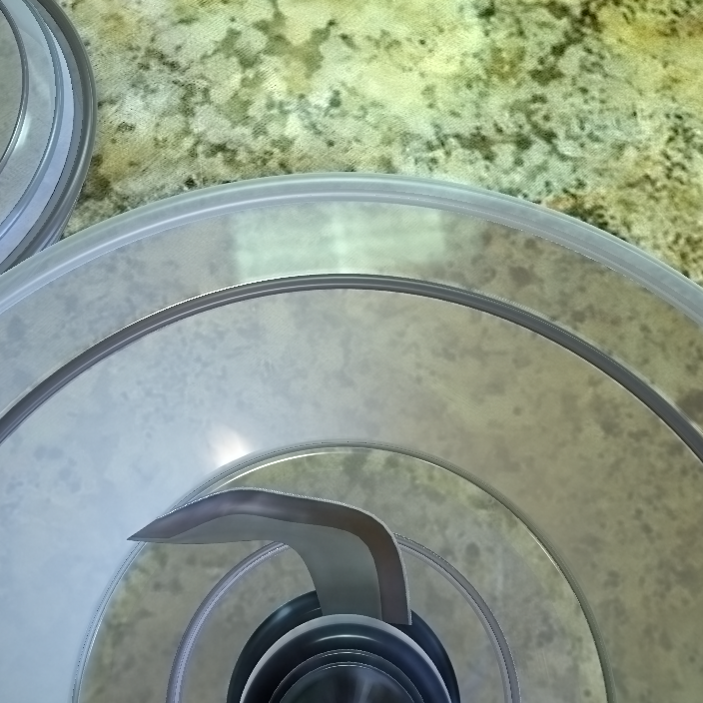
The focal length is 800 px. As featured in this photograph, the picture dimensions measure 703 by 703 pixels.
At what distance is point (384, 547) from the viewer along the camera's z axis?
23.6cm

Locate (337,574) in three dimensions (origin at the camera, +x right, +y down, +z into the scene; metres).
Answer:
(-0.004, 0.066, 0.233)

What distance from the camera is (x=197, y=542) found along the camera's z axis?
235 millimetres

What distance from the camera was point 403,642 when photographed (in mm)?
129

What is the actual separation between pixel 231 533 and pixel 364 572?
0.04m

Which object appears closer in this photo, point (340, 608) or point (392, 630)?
point (392, 630)

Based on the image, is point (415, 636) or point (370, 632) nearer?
point (370, 632)

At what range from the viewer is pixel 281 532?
0.24 metres

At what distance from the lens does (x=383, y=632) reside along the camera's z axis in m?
0.13

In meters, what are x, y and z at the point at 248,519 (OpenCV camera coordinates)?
(-0.031, 0.051, 0.238)

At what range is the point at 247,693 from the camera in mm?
126

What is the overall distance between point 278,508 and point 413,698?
12.2 cm

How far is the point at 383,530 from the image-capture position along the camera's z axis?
238 mm

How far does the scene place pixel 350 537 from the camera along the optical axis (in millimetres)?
237
